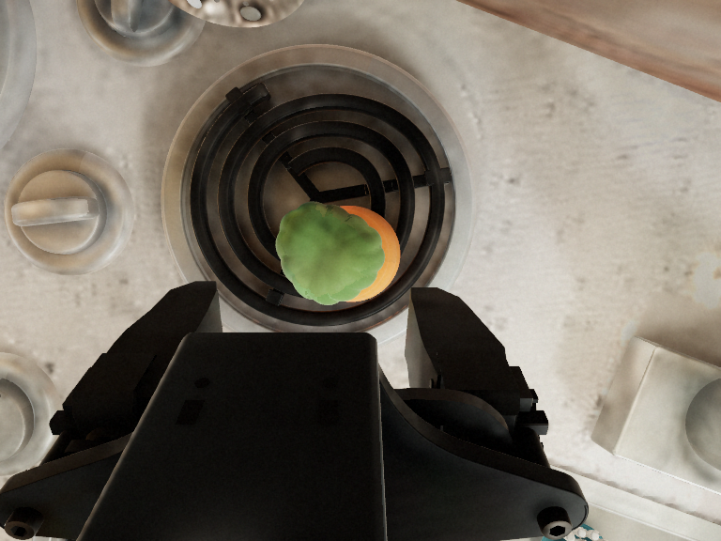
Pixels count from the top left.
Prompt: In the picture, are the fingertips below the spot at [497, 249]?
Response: Yes

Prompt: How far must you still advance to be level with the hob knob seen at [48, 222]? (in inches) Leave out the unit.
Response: 2.7

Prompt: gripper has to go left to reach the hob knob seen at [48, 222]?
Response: Yes

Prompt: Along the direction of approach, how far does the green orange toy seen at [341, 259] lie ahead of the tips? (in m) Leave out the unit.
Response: 0.021

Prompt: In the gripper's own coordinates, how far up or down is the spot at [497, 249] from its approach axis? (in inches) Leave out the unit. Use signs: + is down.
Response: 0.7

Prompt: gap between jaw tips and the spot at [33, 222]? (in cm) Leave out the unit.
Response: 13.7

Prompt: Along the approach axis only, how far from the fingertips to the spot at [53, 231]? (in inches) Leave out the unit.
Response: 2.9

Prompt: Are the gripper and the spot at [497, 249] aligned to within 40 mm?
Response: No

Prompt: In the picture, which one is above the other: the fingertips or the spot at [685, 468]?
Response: The fingertips

